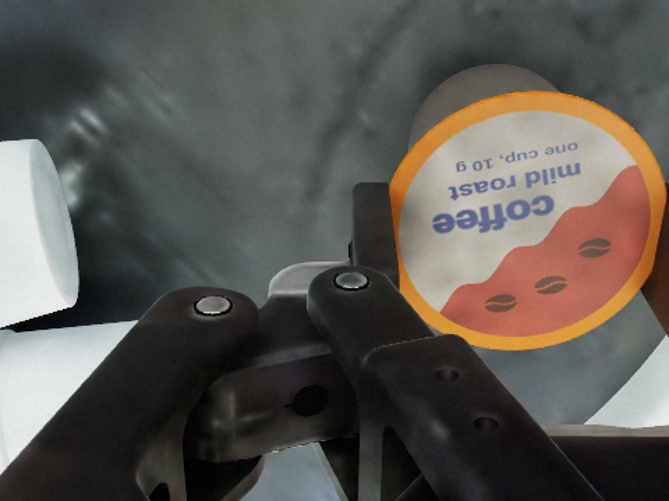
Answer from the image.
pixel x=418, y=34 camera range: 19.6 centimeters
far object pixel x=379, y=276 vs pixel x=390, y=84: pixel x=390, y=84
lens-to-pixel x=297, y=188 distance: 21.2 centimeters
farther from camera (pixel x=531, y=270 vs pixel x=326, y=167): pixel x=326, y=167
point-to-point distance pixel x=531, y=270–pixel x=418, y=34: 6.0 centimeters
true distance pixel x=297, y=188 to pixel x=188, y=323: 9.9 centimeters
